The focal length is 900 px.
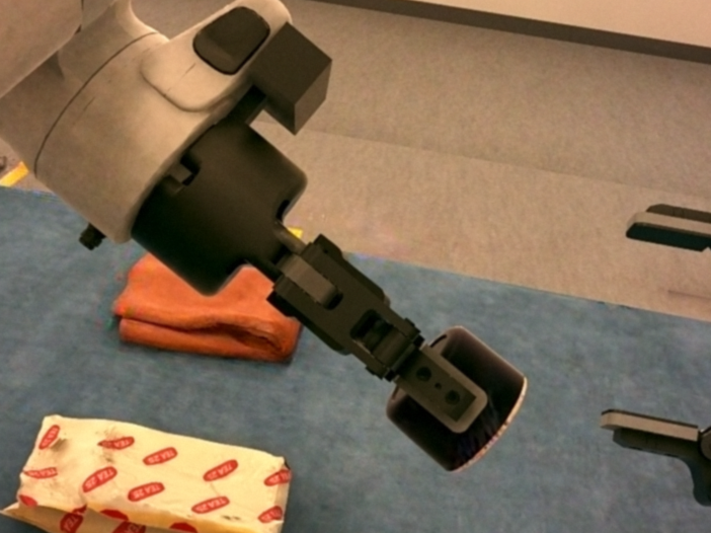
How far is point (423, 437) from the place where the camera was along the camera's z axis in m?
0.409

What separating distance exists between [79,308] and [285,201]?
38.2 centimetres

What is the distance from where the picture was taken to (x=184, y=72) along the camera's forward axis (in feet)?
1.259

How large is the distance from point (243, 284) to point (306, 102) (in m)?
0.360

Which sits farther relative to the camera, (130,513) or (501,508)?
(501,508)

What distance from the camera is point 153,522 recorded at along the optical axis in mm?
508

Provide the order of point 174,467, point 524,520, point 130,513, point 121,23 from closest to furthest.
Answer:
point 121,23
point 130,513
point 174,467
point 524,520

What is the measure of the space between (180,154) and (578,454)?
39.0 cm

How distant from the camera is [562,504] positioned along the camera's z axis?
597 millimetres

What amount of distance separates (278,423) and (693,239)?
325 mm

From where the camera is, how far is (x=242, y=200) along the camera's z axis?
38.5 cm

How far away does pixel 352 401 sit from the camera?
0.663 meters

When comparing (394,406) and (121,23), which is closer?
(121,23)

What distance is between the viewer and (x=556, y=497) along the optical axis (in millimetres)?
602

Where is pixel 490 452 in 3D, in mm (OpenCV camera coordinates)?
(95, 130, 633)

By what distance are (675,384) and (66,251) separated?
52.8cm

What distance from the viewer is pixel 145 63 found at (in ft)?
1.249

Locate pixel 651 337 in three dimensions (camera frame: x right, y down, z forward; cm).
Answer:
(25.8, 6.2, 78.6)

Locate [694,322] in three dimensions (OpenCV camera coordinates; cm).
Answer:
(30.7, 5.1, 81.7)

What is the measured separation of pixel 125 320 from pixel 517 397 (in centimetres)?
38.6

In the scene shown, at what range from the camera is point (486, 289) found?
82.5 cm

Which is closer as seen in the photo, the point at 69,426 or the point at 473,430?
the point at 473,430

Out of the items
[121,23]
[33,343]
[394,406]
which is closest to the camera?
[121,23]
